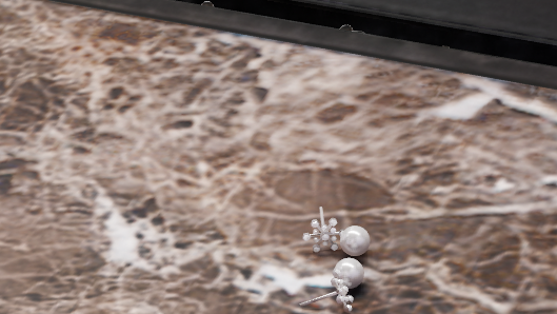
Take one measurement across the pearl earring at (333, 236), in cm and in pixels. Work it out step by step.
Physical size: about 1.4 cm
Endpoints: (310, 225), (364, 252)
Apparent size = sqrt((364 - 310)^2 + (252 - 225)^2) = 60 px
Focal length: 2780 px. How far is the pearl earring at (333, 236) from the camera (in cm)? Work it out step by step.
Distance = focal length * physical size / apparent size = 2780 * 1.4 / 60 = 64.9 cm
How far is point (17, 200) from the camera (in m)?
0.690
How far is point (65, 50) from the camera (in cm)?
73.6
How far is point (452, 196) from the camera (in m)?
0.669
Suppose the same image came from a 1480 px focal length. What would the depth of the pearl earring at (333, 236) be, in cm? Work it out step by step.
Distance = focal length * physical size / apparent size = 1480 * 1.4 / 60 = 34.5 cm
